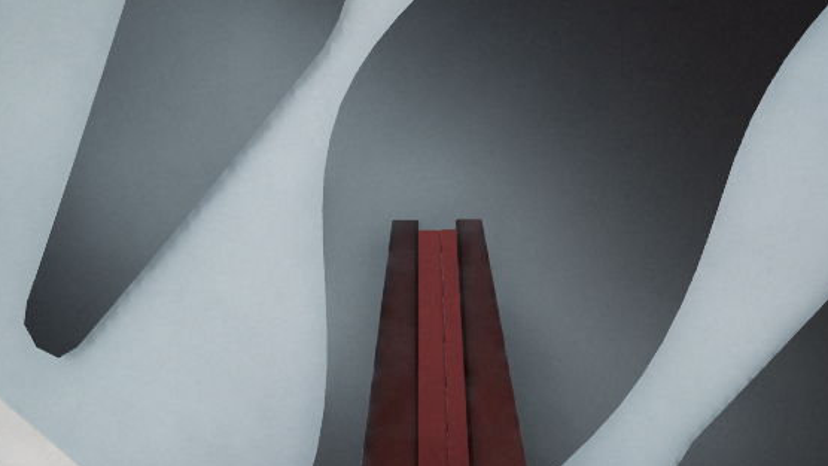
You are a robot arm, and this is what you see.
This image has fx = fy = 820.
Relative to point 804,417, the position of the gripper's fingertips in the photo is higher.
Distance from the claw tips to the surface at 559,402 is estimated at 41 mm.
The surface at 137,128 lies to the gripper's left.
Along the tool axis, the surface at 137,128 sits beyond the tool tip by 41 mm.
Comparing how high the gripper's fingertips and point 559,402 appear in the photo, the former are higher.
